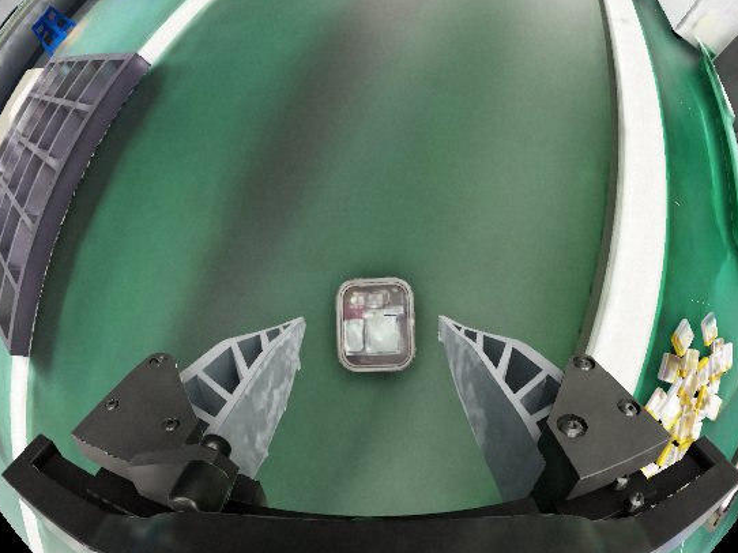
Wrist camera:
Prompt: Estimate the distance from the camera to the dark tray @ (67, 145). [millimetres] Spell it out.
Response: One hundred eighty-three millimetres.

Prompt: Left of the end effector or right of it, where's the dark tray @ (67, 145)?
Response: Left.

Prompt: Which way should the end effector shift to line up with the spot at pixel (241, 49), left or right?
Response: Left.

